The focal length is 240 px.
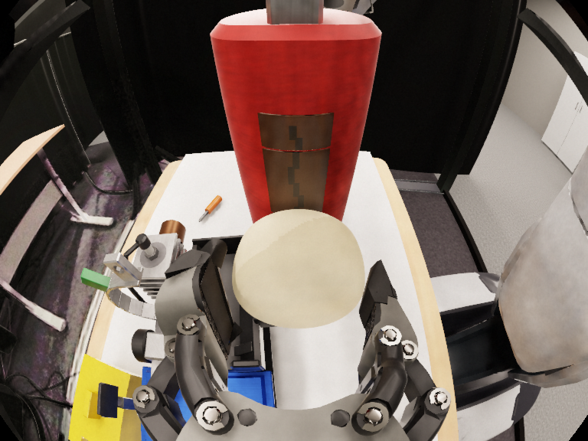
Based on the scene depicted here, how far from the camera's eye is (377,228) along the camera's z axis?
42.9 centimetres

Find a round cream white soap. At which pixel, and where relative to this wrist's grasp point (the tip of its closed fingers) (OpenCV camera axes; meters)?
(319, 278), offset (0.008, -0.003, -0.035)

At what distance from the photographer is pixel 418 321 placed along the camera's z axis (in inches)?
12.17

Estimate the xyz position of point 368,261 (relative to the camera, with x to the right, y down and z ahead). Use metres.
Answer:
(0.123, 0.067, 0.383)

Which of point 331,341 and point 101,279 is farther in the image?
point 331,341

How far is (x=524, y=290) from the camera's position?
190 mm

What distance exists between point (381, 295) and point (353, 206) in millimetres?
379

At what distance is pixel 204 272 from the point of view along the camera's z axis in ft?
0.299

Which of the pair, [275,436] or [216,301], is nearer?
[275,436]

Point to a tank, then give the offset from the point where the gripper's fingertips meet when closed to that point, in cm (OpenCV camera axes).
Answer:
[282,142], offset (-0.6, -5.4, -4.9)

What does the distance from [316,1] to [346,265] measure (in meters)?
0.093

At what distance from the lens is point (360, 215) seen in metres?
0.451

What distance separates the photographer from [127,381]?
0.193 m

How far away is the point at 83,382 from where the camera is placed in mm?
176

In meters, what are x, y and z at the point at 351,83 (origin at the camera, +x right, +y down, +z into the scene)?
(0.018, -0.044, 0.067)

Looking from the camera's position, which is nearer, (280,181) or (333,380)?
(280,181)

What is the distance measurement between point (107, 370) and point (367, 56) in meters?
0.372

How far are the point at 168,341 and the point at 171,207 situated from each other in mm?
454

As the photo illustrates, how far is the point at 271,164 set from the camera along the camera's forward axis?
0.305 ft
